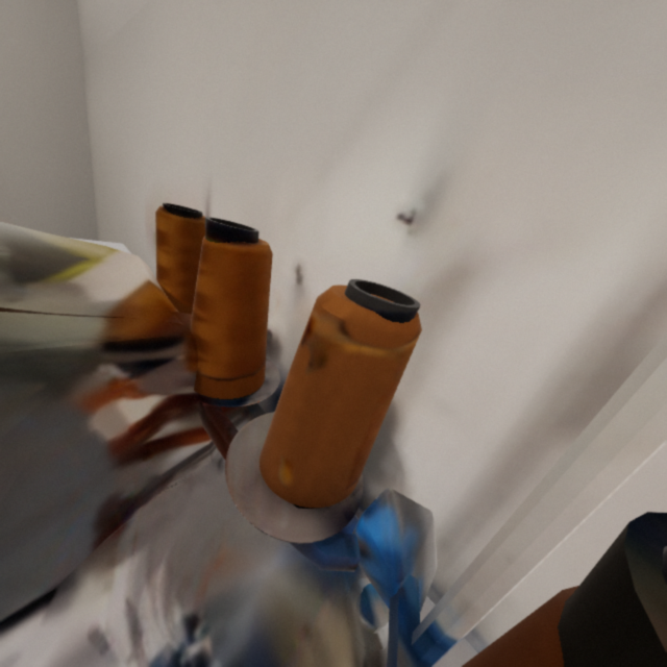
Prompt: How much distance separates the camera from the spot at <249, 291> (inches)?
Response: 7 inches

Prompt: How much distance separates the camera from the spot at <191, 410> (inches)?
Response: 9 inches

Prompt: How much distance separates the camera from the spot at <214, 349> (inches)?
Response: 8 inches

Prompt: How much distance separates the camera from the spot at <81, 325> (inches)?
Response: 6 inches

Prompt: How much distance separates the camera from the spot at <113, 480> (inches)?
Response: 8 inches

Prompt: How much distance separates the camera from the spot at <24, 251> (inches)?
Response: 7 inches

